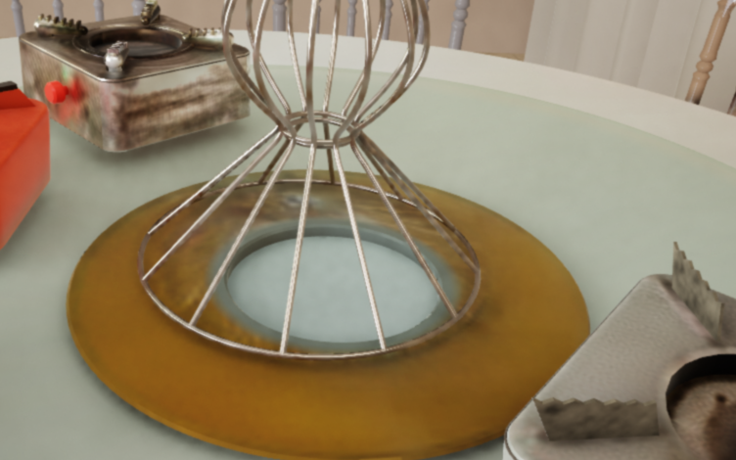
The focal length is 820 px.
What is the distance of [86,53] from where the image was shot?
0.775m

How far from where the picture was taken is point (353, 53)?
1153 mm

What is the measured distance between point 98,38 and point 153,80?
0.421 ft

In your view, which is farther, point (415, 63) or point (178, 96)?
point (415, 63)

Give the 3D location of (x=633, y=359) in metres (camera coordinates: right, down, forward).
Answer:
(0.115, 0.056, 0.355)

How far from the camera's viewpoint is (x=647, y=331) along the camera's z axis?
1.229ft

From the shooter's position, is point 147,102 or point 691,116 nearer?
point 147,102

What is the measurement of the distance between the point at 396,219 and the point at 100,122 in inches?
12.97

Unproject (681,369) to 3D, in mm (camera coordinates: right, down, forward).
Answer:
(136, 60, 355)

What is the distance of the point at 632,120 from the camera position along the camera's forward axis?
3.300 feet

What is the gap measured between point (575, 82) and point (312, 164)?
0.673 meters

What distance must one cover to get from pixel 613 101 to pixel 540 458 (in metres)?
0.844

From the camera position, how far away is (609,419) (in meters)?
0.306

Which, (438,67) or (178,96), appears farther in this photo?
(438,67)

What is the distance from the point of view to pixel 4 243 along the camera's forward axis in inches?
23.45

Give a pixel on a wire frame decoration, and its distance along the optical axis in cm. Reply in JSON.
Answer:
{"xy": [411, 30], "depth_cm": 50.5}

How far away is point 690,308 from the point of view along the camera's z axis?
39.3 cm

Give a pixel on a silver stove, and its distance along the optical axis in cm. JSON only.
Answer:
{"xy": [162, 97], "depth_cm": 76.5}

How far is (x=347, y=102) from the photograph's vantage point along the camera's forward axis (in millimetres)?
596

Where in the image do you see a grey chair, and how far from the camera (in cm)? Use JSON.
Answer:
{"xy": [458, 33], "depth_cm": 150.5}
